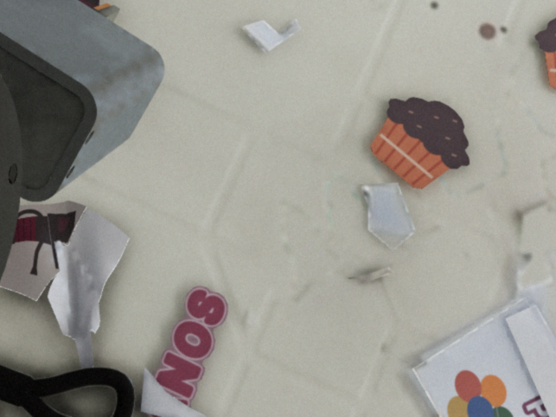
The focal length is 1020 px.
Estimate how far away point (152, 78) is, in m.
0.40
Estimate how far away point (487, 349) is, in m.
0.49
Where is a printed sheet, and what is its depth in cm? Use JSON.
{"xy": [542, 363], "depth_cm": 49.5}
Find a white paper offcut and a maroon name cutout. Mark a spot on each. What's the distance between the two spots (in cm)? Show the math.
White paper offcut: at (163, 400), depth ≈ 46.3 cm
Maroon name cutout: at (178, 382), depth ≈ 46.7 cm
Difference in the image plane ≈ 1.0 cm
Depth difference = 46.7 − 46.3 = 0.4 cm
Distance = √(difference in the image plane² + depth difference²) = √(1.0² + 0.4²) = 1.1 cm
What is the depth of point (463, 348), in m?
0.49
